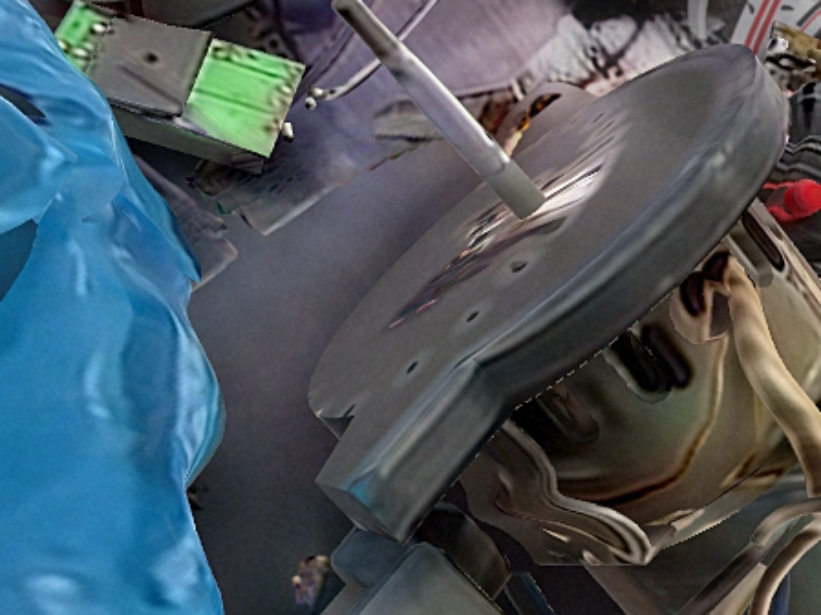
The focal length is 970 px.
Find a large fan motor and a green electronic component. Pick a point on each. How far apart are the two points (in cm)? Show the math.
Large fan motor: pixel (622, 326), depth ~ 15.2 cm
Green electronic component: pixel (181, 92), depth ~ 23.9 cm
Offset across the image ~ 10.1 cm
Depth offset = 23.9 - 15.2 = 8.7 cm
Total distance = sqrt(offset across the image**2 + depth offset**2) = sqrt(10.1**2 + 8.7**2) = 13.3 cm
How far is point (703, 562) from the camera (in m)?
0.186
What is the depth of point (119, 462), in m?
0.155
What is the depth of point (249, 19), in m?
0.276
